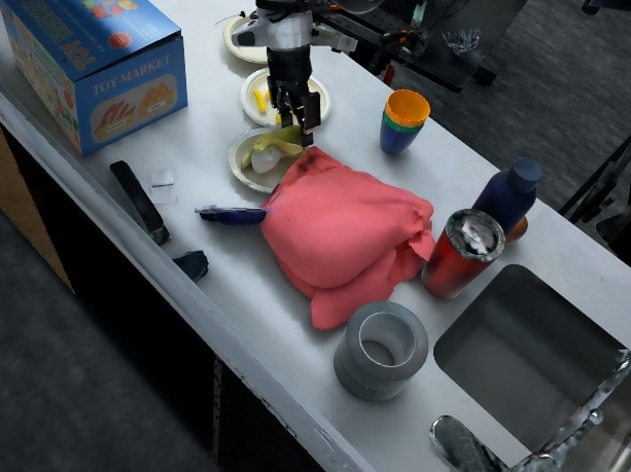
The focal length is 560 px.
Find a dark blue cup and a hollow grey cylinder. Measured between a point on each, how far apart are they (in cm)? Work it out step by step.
Dark blue cup: pixel (390, 143), depth ~ 105.3 cm
Hollow grey cylinder: pixel (412, 346), depth ~ 78.1 cm
Gap across the image ~ 32.0 cm
Depth gap = 105.3 - 78.1 = 27.2 cm
Distance = sqrt(gap across the image**2 + depth gap**2) = sqrt(32.0**2 + 27.2**2) = 42.0 cm
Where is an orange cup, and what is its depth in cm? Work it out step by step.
Location: (411, 115)
Opposite edges: (387, 101), (428, 115)
Size in pixels = sqrt((428 - 387)**2 + (115 - 101)**2) = 43 px
Real size ~ 7.9 cm
Distance from the camera = focal length * real size / size in pixels = 560 * 7.9 / 43 = 102.9 cm
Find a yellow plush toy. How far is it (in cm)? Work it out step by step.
Location: (282, 138)
Opposite edges: (264, 133), (277, 162)
Size in pixels = sqrt((277 - 264)**2 + (162 - 133)**2) = 32 px
Real size ~ 5.6 cm
Distance from the camera = focal length * real size / size in pixels = 560 * 5.6 / 32 = 98.0 cm
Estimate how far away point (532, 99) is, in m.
2.589
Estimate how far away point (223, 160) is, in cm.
102.4
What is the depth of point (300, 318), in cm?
87.5
